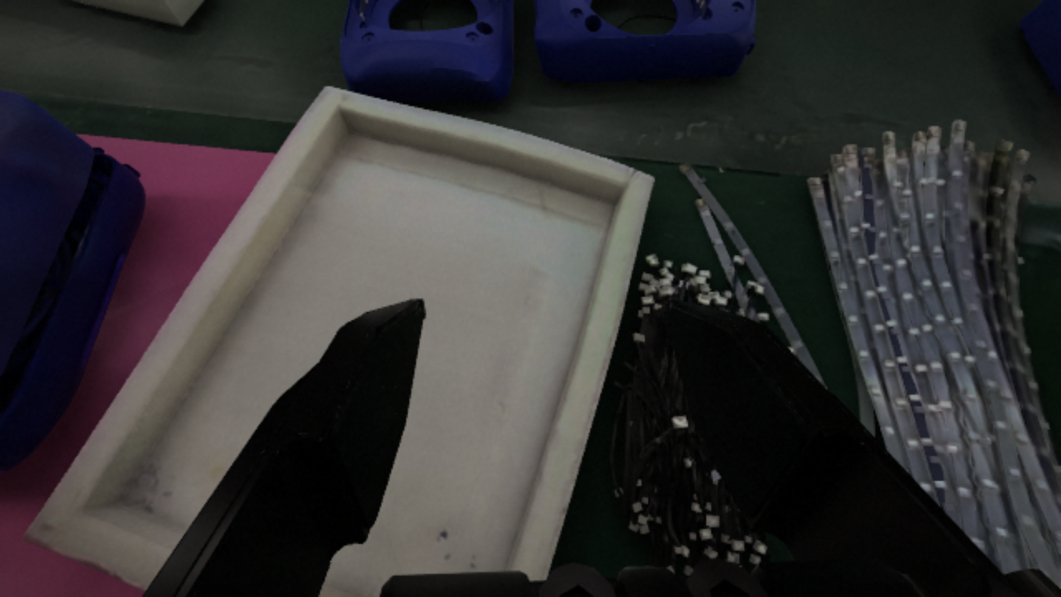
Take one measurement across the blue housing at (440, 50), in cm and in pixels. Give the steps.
Real span ~ 16.5 cm
Endpoints: (340, 50), (513, 50)
Apparent span = 513 - 340 = 173 px
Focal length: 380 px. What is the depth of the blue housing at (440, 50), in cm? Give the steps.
Distance from the camera = focal length * real span / apparent span = 380 * 16.5 / 173 = 36.2 cm
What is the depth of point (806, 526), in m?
0.063
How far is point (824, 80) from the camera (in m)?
0.418
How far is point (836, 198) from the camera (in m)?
0.331
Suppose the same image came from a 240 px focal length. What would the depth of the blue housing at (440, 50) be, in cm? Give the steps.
Distance from the camera = focal length * real span / apparent span = 240 * 16.5 / 173 = 22.9 cm
